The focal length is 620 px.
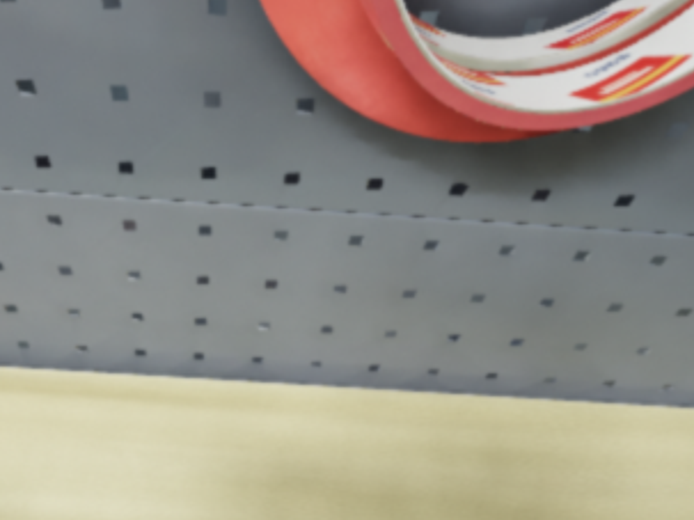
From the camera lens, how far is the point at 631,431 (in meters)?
0.28

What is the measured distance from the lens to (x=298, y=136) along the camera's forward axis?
17.2cm

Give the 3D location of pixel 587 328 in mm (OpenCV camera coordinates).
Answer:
(84, 26, 252)

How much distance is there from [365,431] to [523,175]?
116 millimetres

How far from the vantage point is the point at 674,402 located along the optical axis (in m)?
0.30

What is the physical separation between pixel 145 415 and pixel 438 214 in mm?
133

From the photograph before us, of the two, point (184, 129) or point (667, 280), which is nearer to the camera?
point (184, 129)

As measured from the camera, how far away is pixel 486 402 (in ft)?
0.89

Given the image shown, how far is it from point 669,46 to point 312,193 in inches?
3.48

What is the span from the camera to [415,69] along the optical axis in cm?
11.6

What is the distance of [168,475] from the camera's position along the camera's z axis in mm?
217

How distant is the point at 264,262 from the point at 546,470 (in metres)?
0.14

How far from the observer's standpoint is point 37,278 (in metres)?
0.20

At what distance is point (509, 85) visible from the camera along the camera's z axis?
0.13 metres

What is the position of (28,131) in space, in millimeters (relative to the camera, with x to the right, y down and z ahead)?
(-88, -36, 159)

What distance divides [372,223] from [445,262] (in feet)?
0.10

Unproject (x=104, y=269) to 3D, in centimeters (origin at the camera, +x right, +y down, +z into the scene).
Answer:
(-8.4, 0.3, 20.1)

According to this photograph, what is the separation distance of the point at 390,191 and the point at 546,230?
0.05m

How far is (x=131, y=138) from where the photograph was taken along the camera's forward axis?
16.5cm
